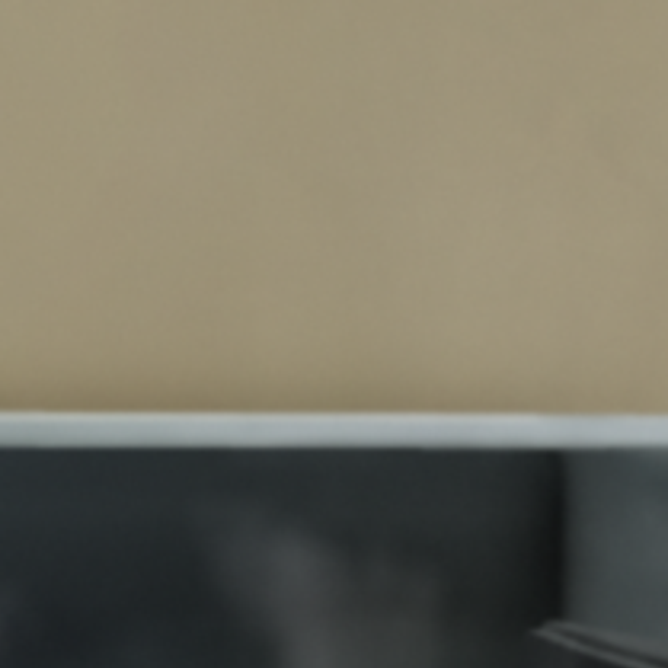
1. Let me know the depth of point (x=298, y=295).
185mm
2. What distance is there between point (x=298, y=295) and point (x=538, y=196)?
27mm
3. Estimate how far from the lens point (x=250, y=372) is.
185mm
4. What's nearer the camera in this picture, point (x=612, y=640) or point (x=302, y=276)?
point (x=612, y=640)
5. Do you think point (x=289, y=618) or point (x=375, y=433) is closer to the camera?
point (x=375, y=433)
